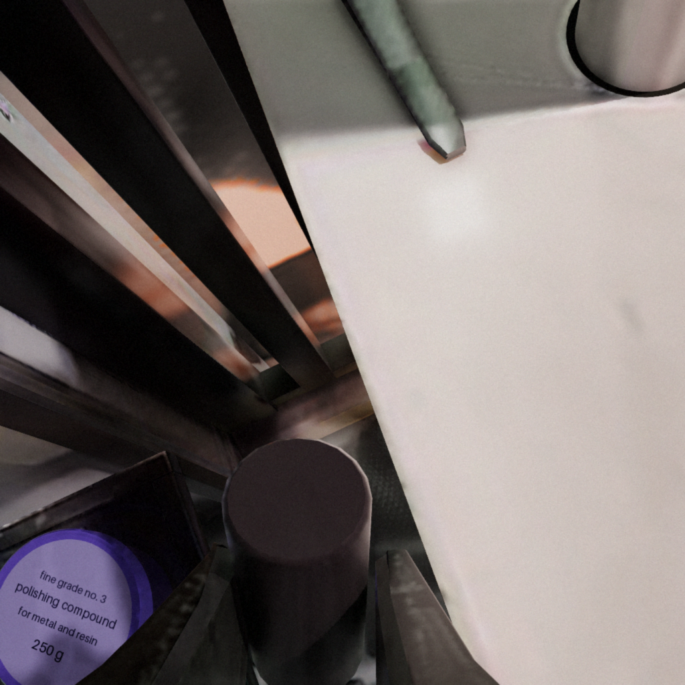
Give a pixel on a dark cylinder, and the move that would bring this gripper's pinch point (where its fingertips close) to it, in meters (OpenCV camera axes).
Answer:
(304, 526), offset (0.001, -0.008, -0.024)

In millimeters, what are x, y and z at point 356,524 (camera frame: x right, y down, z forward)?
(2, 21, 94)

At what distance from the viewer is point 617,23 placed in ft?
0.428

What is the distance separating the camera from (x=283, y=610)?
0.100 meters

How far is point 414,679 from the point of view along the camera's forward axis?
7.7cm

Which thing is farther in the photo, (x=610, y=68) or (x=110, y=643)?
(x=110, y=643)

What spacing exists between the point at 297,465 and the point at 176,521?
460mm

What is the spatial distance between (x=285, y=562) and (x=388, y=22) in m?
0.104

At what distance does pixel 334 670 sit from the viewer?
11.7cm

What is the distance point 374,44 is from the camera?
0.150 metres

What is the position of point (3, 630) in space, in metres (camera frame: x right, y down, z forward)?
(-0.192, 0.163, 0.461)

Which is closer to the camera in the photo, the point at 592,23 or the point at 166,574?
the point at 592,23

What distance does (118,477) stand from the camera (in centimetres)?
55.0

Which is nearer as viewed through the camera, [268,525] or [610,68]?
[268,525]

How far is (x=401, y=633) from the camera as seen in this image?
3.45 inches

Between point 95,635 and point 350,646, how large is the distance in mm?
383

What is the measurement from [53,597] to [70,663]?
0.038 metres

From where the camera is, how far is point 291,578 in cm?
9.3
